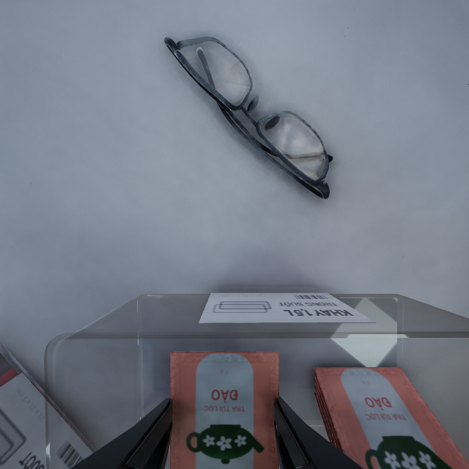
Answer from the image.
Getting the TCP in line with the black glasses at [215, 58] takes 7 mm to the left and 224 mm up.
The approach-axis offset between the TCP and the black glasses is 17 mm.
